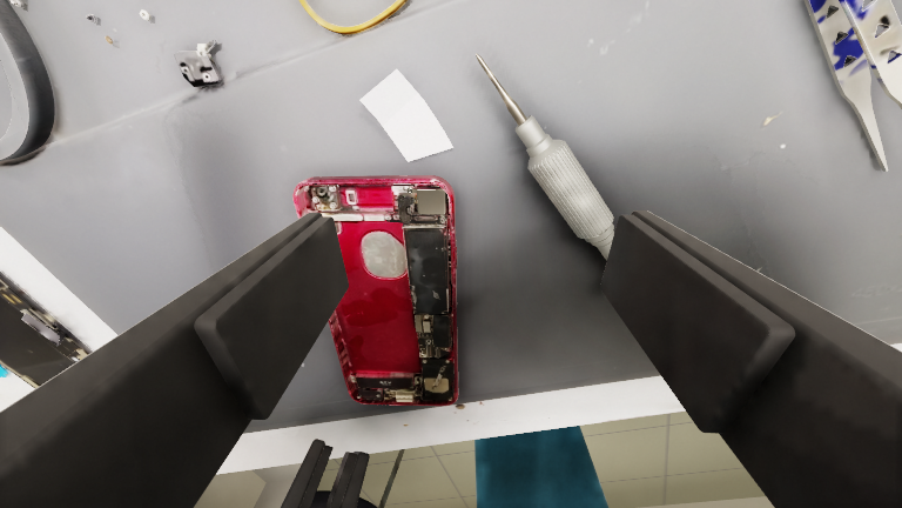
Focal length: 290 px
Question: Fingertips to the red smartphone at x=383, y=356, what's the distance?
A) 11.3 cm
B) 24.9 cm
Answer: A

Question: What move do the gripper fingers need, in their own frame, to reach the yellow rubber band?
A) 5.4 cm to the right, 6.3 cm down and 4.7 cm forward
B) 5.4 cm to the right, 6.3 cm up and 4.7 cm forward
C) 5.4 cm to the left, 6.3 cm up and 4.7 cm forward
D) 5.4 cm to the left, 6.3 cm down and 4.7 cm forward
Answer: C

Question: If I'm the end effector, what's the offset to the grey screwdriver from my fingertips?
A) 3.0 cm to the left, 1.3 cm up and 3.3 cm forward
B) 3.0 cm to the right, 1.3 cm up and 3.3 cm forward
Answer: B

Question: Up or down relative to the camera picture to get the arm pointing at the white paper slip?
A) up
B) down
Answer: A

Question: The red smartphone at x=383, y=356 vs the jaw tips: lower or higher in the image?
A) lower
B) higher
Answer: A

